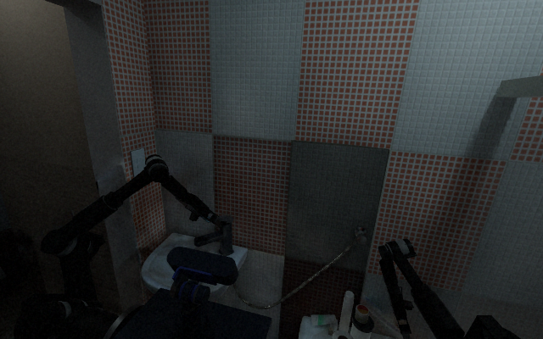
Which of these two is further from the camera: pixel x=25, y=238, the small pot at x=360, y=317?

pixel x=25, y=238

Which of these two is further from the camera: pixel x=12, y=108, the long white tube at x=344, y=327?

pixel x=12, y=108

Which of these two is further from the camera: pixel x=241, y=171, pixel x=243, y=277?

pixel x=243, y=277

